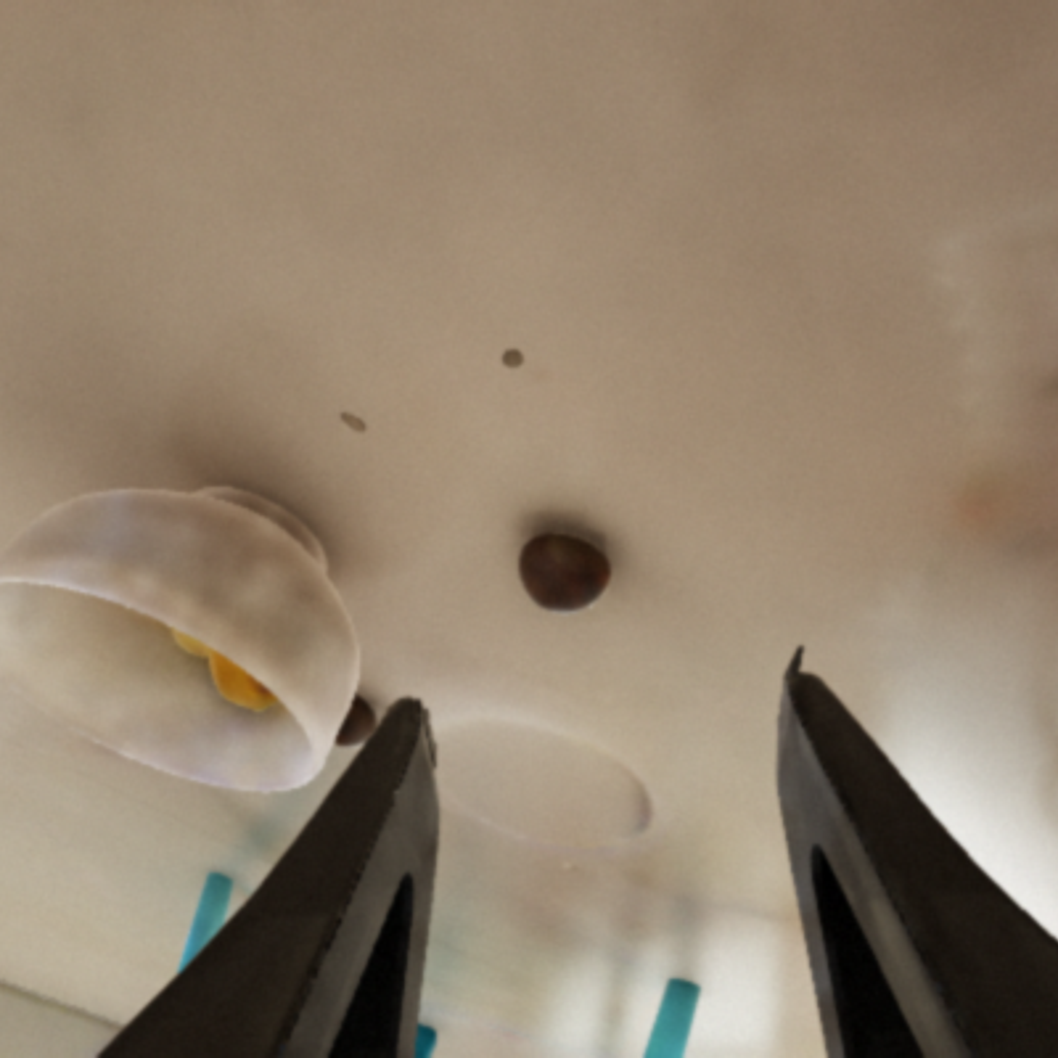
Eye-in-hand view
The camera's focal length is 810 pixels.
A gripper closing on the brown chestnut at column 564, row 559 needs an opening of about 28 mm.
